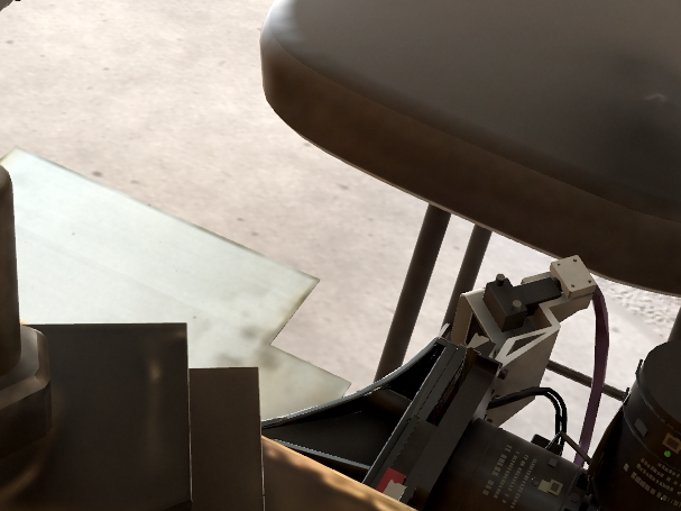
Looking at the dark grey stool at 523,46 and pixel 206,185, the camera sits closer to the dark grey stool at 523,46.
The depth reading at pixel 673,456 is 0.377 m.
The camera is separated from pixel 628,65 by 0.861 m.
